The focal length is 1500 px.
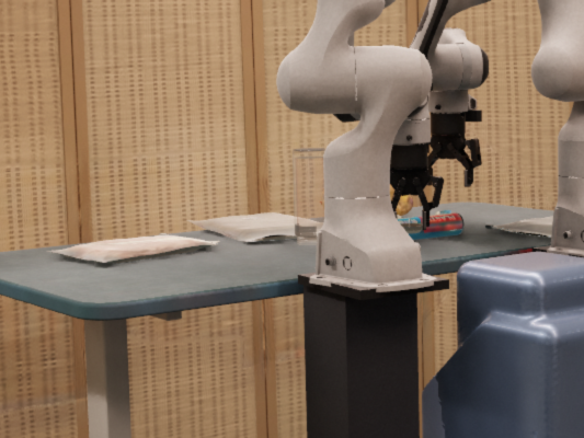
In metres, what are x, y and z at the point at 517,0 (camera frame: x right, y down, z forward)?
(0.559, -0.541, 3.697)

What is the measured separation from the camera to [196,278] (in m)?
2.612

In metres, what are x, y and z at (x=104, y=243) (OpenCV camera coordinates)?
(-0.365, 0.048, 2.917)

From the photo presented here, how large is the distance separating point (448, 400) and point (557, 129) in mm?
1316

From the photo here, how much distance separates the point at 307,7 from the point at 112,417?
1403 millimetres

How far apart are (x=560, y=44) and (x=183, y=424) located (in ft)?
4.929

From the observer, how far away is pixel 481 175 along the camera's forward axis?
151.98 inches

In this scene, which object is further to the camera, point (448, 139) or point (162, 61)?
point (162, 61)

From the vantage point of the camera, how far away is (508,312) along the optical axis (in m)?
2.425

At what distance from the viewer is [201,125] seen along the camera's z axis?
362.7 centimetres

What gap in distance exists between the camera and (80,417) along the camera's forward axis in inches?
138.18

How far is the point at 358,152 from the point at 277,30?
133.6cm

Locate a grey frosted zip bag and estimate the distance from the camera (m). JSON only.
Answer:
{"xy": [270, 226], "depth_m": 3.150}

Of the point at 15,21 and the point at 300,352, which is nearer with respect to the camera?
the point at 15,21

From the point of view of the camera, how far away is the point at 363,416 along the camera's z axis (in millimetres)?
2474

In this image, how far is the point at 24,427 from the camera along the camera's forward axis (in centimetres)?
342.6

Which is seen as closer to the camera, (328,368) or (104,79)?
(328,368)

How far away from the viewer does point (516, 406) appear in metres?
2.402
